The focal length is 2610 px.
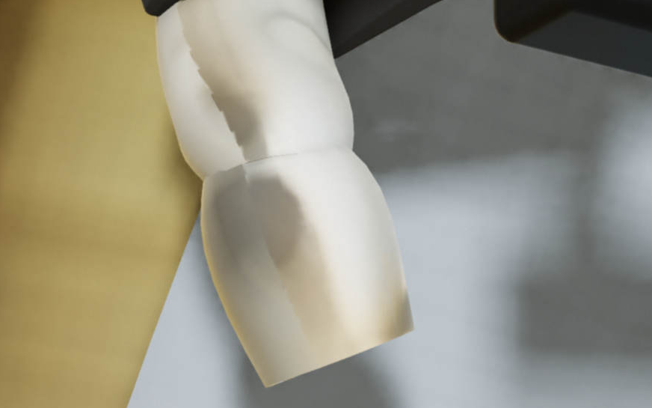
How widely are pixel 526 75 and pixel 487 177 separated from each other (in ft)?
0.107

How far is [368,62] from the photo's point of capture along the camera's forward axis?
2.211 ft

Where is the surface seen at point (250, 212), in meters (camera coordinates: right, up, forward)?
(-0.015, -0.002, 0.507)

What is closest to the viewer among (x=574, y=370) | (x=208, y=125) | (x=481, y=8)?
(x=208, y=125)

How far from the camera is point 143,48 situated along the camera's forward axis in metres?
0.674

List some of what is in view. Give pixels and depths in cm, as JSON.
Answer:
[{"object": "small bent whitish tube", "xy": [226, 98], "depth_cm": 51.5}]

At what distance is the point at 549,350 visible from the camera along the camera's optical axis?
0.640m

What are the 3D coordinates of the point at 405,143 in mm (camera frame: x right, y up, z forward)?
(20, 15, 664)

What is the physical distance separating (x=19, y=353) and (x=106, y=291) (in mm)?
27

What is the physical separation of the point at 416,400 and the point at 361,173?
12.6cm

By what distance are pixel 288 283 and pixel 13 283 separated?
0.508 feet

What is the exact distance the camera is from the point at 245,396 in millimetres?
628

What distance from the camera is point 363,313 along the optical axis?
50.4 cm

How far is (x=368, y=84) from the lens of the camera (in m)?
0.671

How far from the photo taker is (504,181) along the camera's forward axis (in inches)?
26.01

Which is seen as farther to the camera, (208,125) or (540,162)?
(540,162)

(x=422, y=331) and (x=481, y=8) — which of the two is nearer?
(x=422, y=331)

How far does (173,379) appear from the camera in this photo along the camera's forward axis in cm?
62.9
